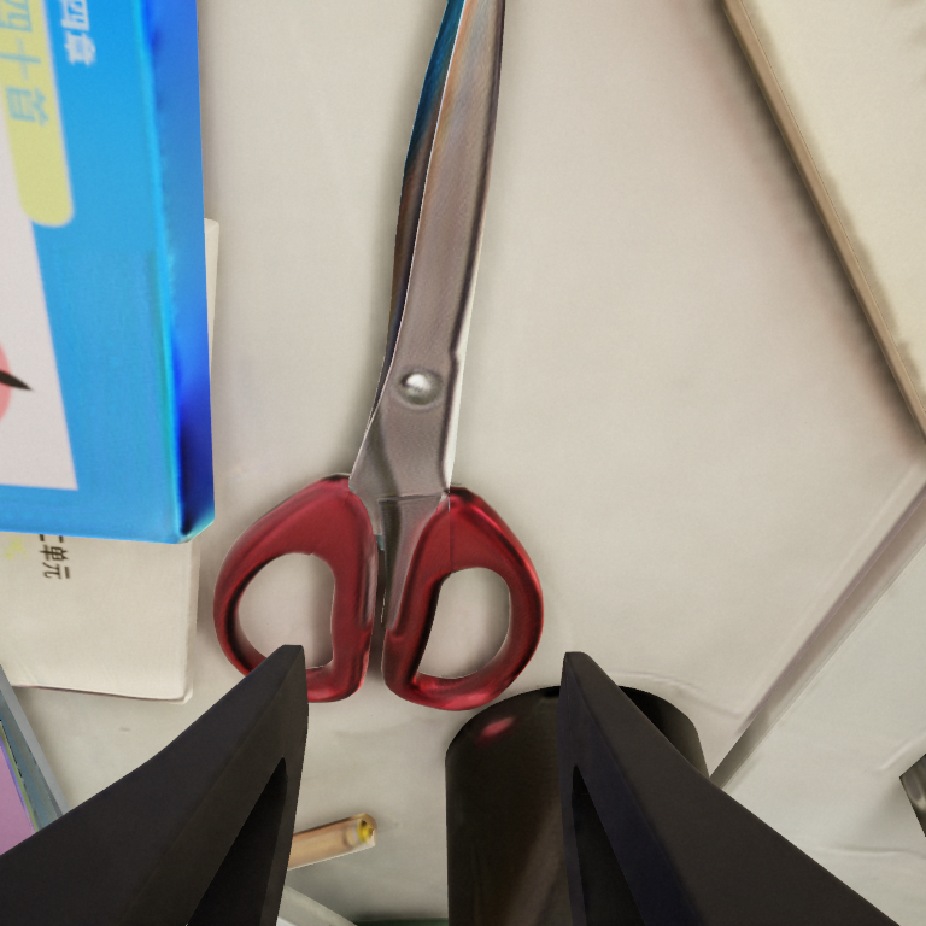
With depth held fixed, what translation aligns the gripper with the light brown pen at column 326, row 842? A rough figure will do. 2 inches to the left and 7 inches down
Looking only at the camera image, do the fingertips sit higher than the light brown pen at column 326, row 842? yes
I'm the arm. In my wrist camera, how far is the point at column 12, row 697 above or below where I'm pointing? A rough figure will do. 3 inches down
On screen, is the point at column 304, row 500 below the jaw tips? no
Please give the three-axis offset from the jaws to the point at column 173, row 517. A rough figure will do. 2 inches to the left, 0 inches up and 2 inches forward
